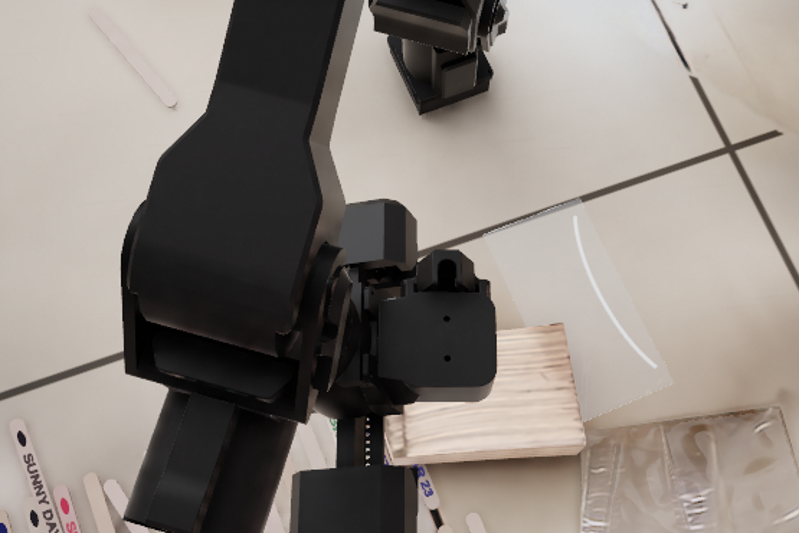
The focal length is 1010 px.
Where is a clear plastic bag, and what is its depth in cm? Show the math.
Location: (560, 257)
Edges: (529, 216), (625, 404)
Size in the image = √((625 − 529)² + (404 − 216)²) = 211 px
Physical size ≈ 15.6 cm
Distance = focal length × physical size ÷ size in the image = 1010 × 15.6 ÷ 211 = 74.7 cm
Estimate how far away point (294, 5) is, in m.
0.35
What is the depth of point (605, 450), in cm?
69.7
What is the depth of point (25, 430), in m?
0.69
